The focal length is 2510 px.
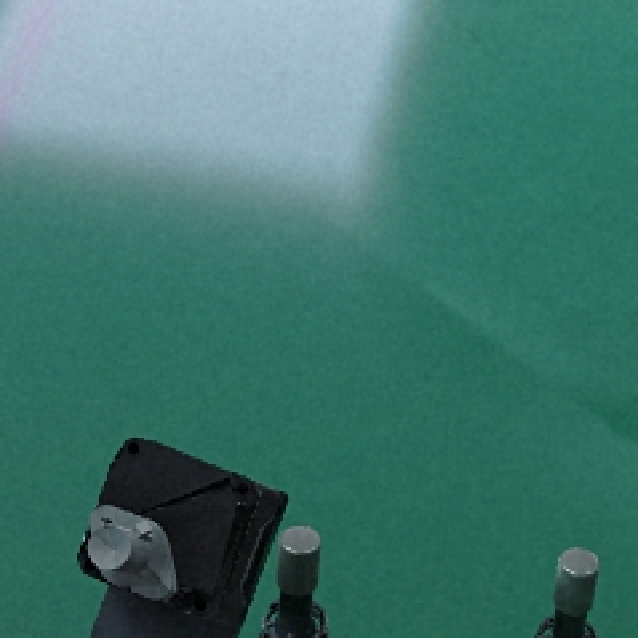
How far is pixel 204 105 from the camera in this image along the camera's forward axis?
786 millimetres

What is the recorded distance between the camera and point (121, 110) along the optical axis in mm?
782

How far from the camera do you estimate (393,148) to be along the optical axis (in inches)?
30.46

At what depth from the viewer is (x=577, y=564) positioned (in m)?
0.523

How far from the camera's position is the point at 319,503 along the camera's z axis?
0.653 metres

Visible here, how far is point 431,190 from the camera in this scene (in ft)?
2.487

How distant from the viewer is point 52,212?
742 millimetres

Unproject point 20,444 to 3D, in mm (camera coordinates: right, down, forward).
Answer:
(-79, 33, 665)

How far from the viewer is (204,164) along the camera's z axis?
76.3 cm

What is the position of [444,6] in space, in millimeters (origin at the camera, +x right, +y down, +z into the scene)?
(42, -103, 835)

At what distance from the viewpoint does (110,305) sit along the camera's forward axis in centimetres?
71.0

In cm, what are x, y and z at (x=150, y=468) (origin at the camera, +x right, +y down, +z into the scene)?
(-2.9, 2.5, 42.7)
